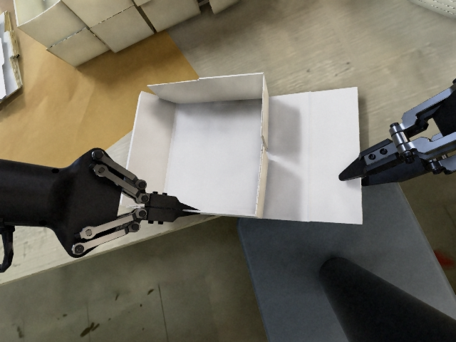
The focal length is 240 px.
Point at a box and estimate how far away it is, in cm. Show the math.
Position in the image: (130, 31)
Edge pixels: (114, 15), (132, 44)
Size in pixels = sqrt((132 - 114)**2 + (44 - 15)**2) = 34 px
Actual size ~ 5.1 cm
Distance from the camera = focal length * actual size / size in pixels = 240 * 5.1 / 34 = 36.0 cm
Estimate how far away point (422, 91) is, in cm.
26.7
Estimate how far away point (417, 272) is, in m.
0.710
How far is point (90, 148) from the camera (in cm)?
37.1
